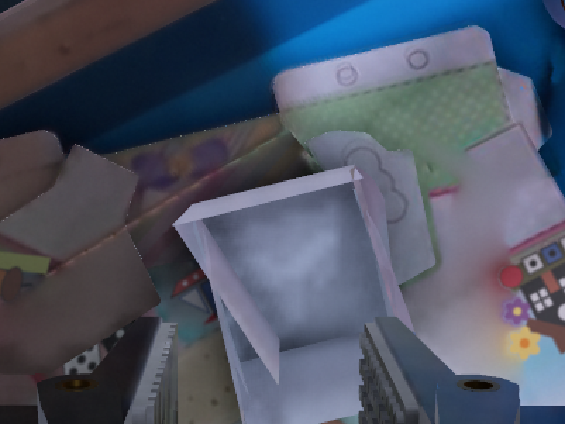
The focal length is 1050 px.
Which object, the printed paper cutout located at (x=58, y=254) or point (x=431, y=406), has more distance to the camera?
printed paper cutout located at (x=58, y=254)
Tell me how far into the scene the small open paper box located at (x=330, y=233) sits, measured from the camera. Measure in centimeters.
30.2
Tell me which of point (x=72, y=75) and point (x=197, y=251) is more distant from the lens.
point (x=72, y=75)
